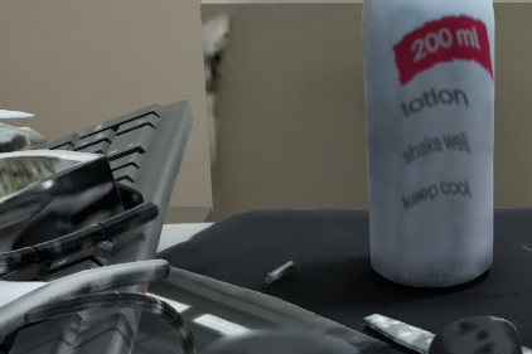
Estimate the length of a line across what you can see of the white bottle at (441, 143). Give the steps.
True size ≈ 4.6 cm
Edge pixels: (367, 143), (492, 143)
Size in the image = 492 - 367 = 125 px
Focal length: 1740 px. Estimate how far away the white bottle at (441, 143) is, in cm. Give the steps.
Depth = focal length · true size / size in the image = 1740 · 4.6 / 125 = 64.0 cm
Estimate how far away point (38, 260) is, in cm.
50.2
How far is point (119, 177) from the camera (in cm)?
60.5
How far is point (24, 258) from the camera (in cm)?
49.8
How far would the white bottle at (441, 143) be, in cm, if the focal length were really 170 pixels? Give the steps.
Depth = focal length · true size / size in the image = 170 · 4.6 / 125 = 6.3 cm
